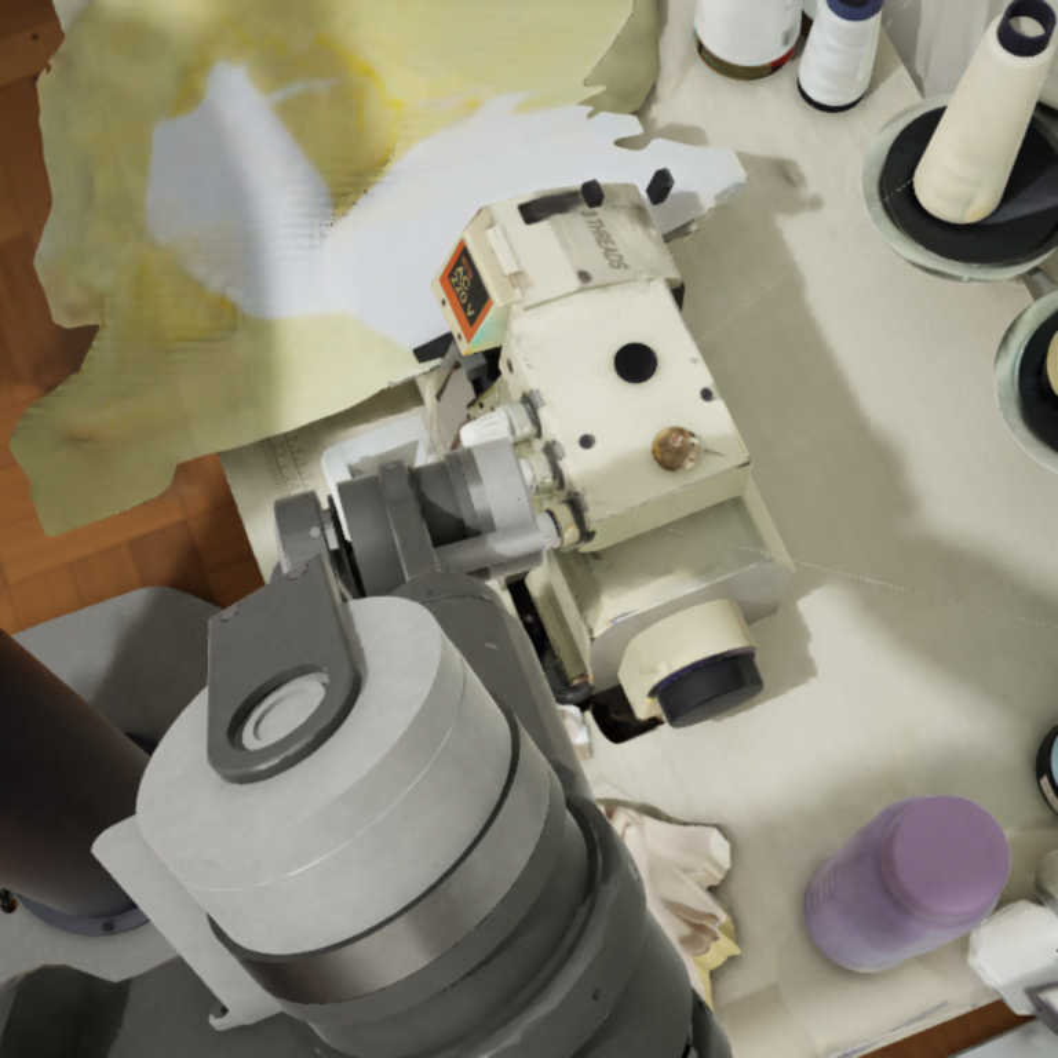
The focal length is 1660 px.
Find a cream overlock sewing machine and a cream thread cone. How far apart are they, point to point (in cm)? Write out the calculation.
Cream overlock sewing machine: pixel (601, 251), depth ≈ 91.2 cm
Cream thread cone: pixel (970, 199), depth ≈ 96.0 cm
Difference across the image ≈ 21.9 cm
Depth difference = 96.0 - 91.2 = 4.8 cm
Total distance = √(difference across the image² + depth difference²) = √(21.9² + 4.8²) = 22.4 cm
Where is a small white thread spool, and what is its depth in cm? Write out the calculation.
Position in the image: (831, 32)
Edge pixels: (806, 46), (874, 60)
Apparent size = √((874 - 806)² + (60 - 46)²) = 69 px
Physical size ≈ 4.7 cm
Depth = focal length × physical size / apparent size = 1660 × 4.7 / 69 = 113.1 cm
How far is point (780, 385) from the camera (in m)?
1.096
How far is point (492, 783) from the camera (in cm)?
33.3
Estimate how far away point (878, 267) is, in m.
1.123
